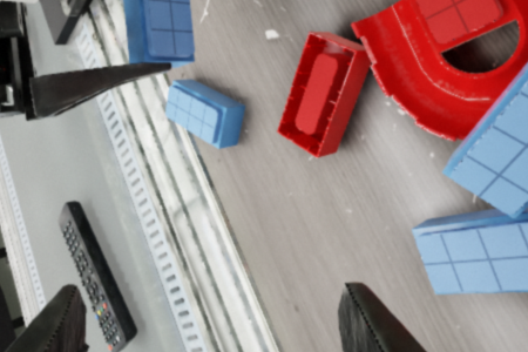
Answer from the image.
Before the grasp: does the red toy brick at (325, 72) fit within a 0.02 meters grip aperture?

no

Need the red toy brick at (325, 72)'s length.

about 0.067 meters

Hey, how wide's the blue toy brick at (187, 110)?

about 0.037 meters

